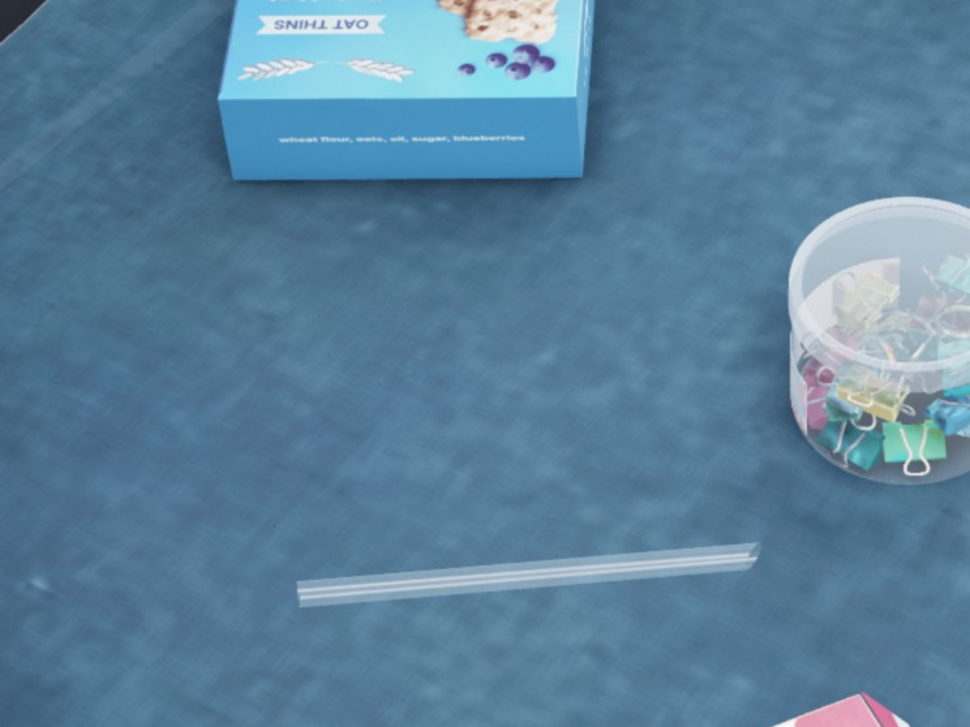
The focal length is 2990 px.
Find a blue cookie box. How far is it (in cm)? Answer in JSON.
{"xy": [476, 28], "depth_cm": 134.6}
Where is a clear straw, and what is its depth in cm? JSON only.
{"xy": [486, 581], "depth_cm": 118.8}
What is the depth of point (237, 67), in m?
1.333
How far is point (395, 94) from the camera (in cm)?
131.8
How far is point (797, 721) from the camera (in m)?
1.090
